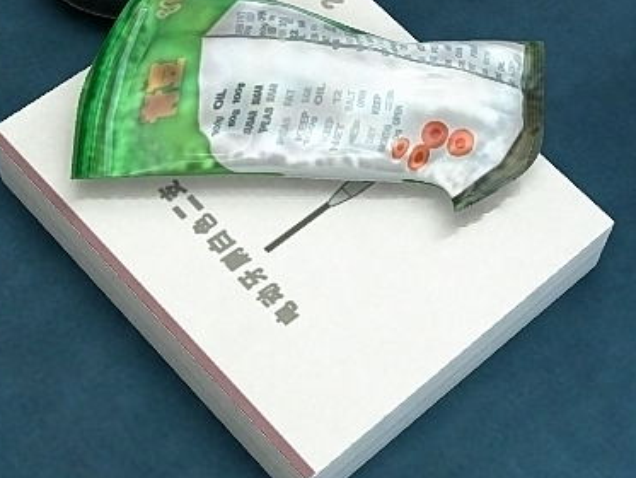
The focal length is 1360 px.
Guess how far point (505, 205) is from the lens. Tell me briefly.
22.3 inches or so.
depth of point (249, 19)
Tell me briefly.
I'd say 22.7 inches.
Guess how far point (488, 154) is from the lens. Tell me briefly.
It's roughly 21.7 inches from the lens.
